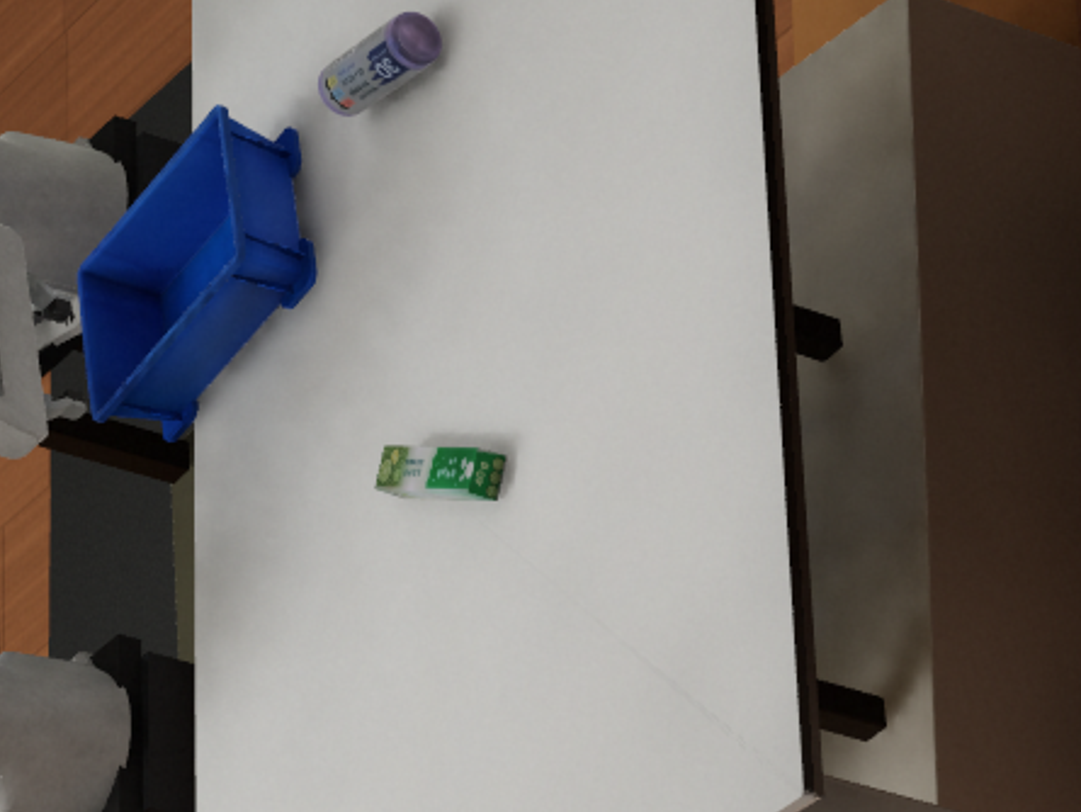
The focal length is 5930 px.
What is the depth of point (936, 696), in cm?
486.1
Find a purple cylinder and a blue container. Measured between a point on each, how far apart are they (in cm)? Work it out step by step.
Purple cylinder: at (406, 32), depth ≈ 461.8 cm
Blue container: at (231, 273), depth ≈ 468.0 cm
Offset in the image plane ≈ 23.3 cm
Depth offset = 468.0 − 461.8 = 6.2 cm
Straight-line distance = √(offset in the image plane² + depth offset²) = √(23.3² + 6.2²) = 24.1 cm
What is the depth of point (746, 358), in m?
4.14
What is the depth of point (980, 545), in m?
4.96
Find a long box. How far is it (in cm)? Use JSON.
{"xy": [426, 472], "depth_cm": 442.4}
